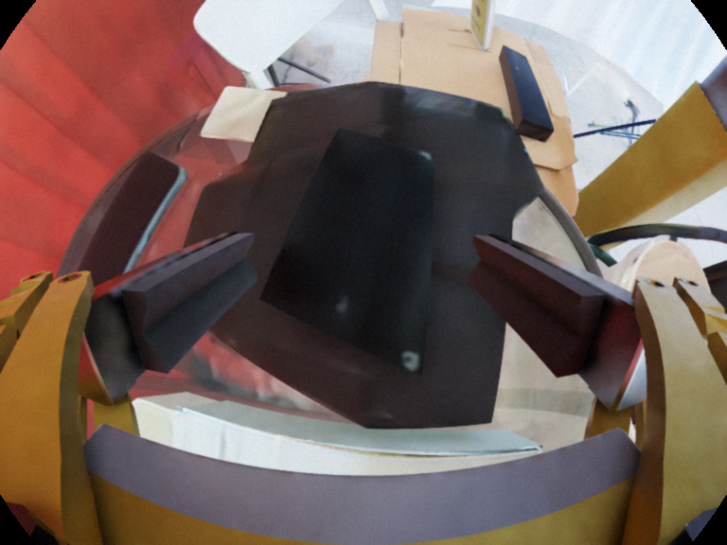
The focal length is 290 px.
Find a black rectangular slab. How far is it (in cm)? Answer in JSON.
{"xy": [381, 288], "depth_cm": 13.1}
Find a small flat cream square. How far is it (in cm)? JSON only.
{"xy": [239, 109], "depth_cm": 22.2}
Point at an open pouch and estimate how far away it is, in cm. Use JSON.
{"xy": [481, 23], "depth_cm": 35.9}
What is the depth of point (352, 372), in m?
0.152
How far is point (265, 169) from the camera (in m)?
0.194
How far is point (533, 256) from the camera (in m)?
0.079
